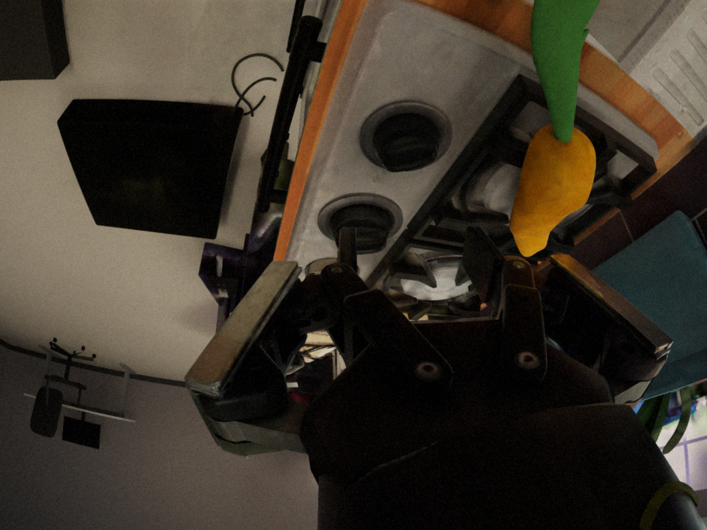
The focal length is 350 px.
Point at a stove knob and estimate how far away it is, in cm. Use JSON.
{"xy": [420, 133], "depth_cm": 16.2}
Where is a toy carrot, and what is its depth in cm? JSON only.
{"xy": [548, 181], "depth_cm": 13.5}
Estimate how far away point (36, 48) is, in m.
0.442
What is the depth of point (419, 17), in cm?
11.9
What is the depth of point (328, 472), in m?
0.062
